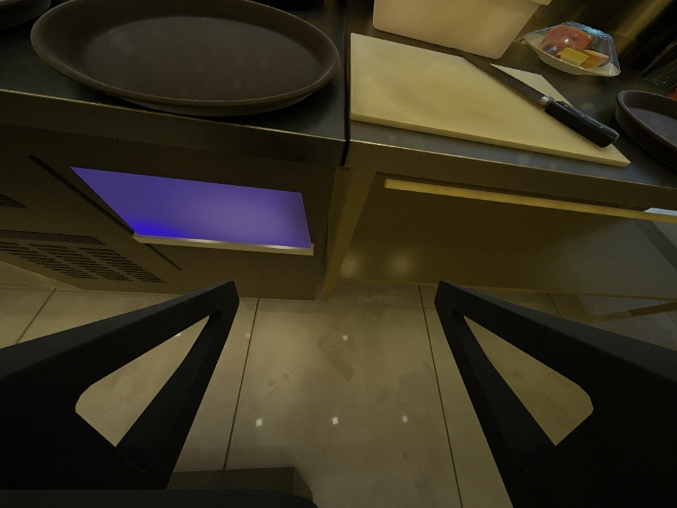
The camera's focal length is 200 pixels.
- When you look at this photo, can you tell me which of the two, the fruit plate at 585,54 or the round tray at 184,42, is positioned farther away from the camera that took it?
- the fruit plate
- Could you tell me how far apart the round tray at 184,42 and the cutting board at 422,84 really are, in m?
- 0.366 m
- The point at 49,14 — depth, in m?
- 0.232 m
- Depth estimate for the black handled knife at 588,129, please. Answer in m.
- 0.315 m
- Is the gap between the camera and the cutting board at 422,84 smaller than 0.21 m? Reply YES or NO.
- NO
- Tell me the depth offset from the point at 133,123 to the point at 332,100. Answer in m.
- 0.056 m
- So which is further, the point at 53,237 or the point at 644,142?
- the point at 53,237
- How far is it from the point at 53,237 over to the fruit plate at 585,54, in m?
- 1.285 m
